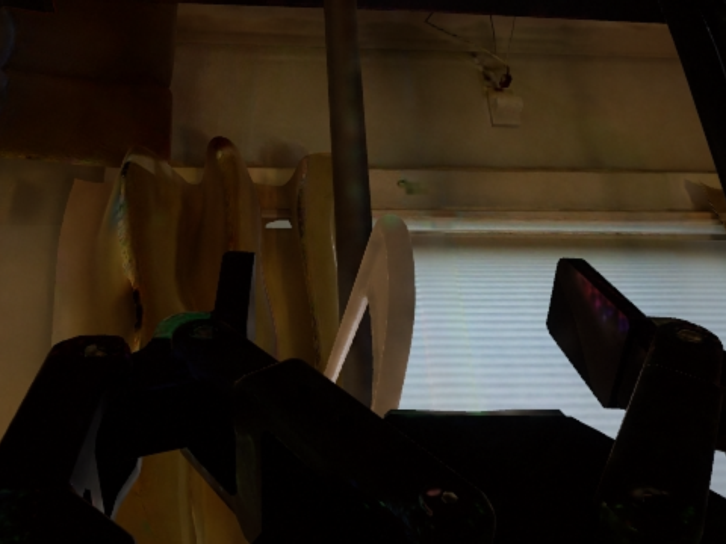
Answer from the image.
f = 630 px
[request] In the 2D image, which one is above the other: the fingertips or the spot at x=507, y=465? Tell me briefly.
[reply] The fingertips appear above the spot at x=507, y=465 in the 2D image.
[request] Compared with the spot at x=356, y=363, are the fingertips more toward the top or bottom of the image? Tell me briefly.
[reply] The fingertips are closer to the top edge than the spot at x=356, y=363.
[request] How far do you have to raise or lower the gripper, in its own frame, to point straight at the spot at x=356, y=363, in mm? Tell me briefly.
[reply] You'd move 118 mm down.
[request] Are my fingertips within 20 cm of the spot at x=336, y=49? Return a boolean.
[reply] false
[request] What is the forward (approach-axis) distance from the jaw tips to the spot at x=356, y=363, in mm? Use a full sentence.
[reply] To be level with the spot at x=356, y=363, the gripper must still advance 131 mm.
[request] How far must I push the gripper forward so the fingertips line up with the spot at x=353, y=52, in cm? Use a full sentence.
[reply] The fingertips would draw level with the spot at x=353, y=52 after a forward move of 30.9 cm.
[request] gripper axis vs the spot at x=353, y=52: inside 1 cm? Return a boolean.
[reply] false
